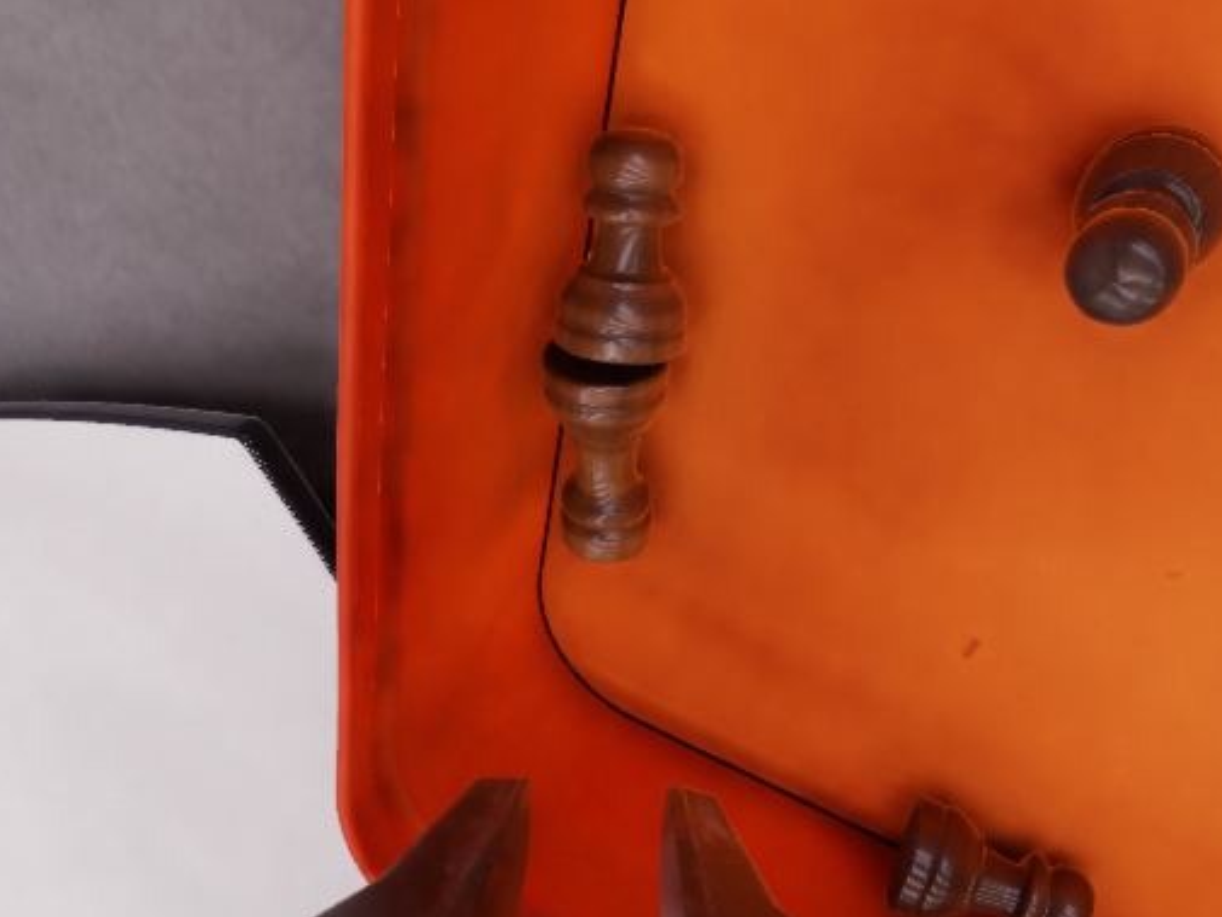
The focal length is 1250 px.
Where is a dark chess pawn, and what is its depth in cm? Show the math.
Position in the image: (615, 327)
Edge pixels: (620, 128), (620, 365)
Apparent size = 365 - 128 = 237 px
Real size ≈ 2.8 cm
Depth = focal length · real size / apparent size = 1250 · 2.8 / 237 = 14.8 cm
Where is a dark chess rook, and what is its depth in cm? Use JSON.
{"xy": [603, 499], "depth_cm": 17.7}
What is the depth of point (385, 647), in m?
0.16
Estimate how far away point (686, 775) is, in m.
0.21
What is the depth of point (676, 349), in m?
0.16
